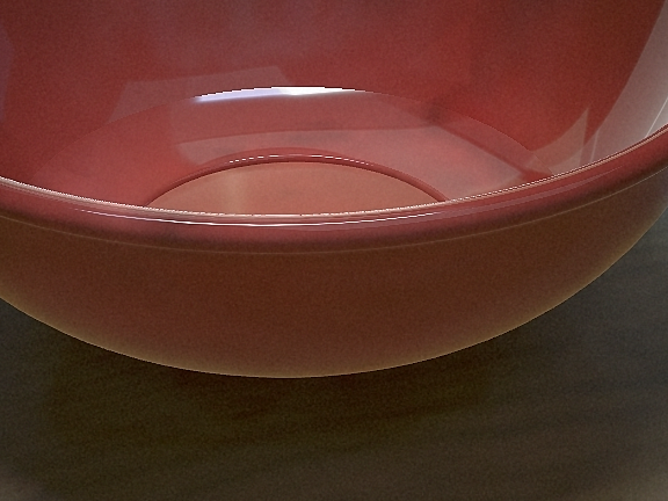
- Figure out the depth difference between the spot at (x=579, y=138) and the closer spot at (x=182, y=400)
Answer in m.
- Looks like 0.043 m.
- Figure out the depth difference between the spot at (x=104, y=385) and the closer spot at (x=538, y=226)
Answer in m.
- Looks like 0.051 m.
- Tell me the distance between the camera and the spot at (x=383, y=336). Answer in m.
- Around 0.236 m.
